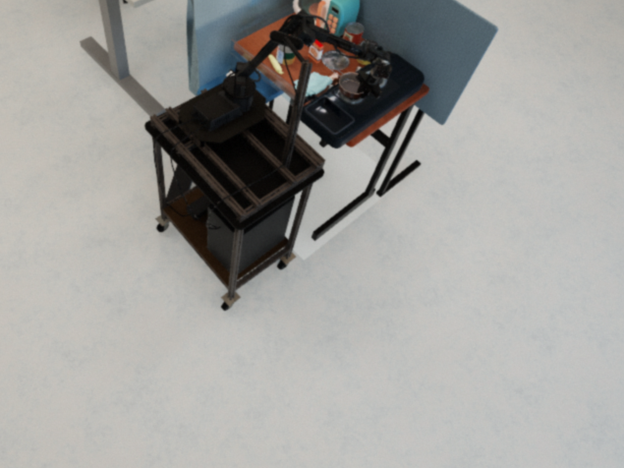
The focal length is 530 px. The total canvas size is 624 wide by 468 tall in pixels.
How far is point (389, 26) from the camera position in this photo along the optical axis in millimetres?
1882

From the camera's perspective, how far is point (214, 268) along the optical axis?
77.79 inches

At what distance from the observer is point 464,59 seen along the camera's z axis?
69.33 inches

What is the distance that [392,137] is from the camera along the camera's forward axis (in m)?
2.100

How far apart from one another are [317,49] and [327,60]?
7.3 cm

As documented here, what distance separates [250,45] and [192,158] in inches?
21.48

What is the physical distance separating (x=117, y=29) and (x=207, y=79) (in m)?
0.657

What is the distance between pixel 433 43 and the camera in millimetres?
1803

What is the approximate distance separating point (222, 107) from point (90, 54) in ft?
4.691

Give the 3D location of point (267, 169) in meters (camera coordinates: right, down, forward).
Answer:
(-0.138, -0.201, 1.657)

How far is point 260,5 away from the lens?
195.3 centimetres

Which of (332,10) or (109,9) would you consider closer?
(332,10)

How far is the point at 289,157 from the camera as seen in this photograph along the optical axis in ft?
5.307

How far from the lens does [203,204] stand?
6.771 feet

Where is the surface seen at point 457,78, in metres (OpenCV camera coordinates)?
(0.483, -0.521, 1.821)

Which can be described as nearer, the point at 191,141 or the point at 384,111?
the point at 191,141

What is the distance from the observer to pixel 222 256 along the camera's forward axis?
6.329 ft

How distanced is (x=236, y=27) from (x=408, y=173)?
1.084 meters

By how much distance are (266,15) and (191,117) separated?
0.652 meters

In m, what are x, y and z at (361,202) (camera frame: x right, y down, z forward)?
(0.217, -0.144, 2.417)

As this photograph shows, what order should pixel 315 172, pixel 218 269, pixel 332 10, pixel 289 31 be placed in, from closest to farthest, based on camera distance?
pixel 289 31 < pixel 315 172 < pixel 332 10 < pixel 218 269

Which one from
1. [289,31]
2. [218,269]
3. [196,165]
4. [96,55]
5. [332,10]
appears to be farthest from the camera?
[96,55]

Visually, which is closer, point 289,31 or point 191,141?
point 289,31
